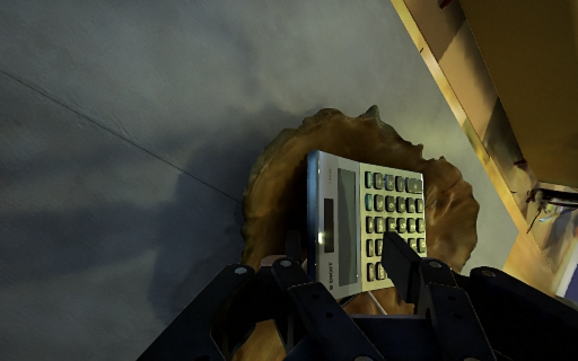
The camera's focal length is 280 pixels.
For the fingertips, which is closer: pixel column 384, row 212 or pixel column 178, row 19? pixel column 384, row 212
Tell the distance of the fingers tips to pixel column 137, row 288. around 13.4 centimetres
